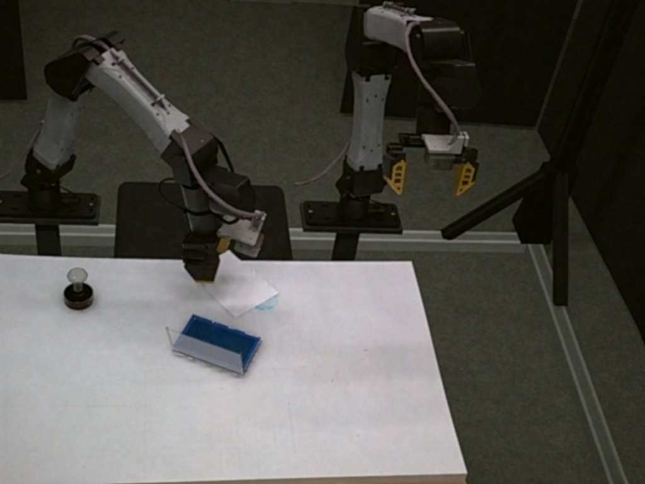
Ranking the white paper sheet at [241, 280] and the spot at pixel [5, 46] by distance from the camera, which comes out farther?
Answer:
the spot at pixel [5, 46]
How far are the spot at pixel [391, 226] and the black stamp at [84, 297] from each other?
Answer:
0.64 metres
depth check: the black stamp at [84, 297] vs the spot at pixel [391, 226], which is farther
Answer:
the spot at pixel [391, 226]
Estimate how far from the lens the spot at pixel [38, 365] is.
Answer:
1.61 metres
